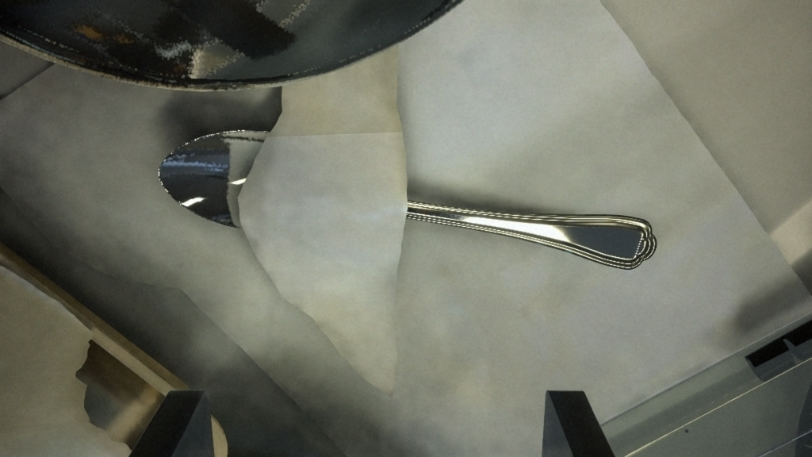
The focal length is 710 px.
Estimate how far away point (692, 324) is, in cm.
26.5
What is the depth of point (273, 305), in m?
0.26
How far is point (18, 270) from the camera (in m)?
0.22
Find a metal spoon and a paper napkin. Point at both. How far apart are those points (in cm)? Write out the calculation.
Metal spoon: at (607, 247), depth ≈ 25.5 cm
Paper napkin: at (331, 128), depth ≈ 23.1 cm
Offset across the image ≈ 10.4 cm
Depth offset = 25.5 - 23.1 = 2.4 cm
Straight-line distance = √(offset across the image² + depth offset²) = √(10.4² + 2.4²) = 10.7 cm
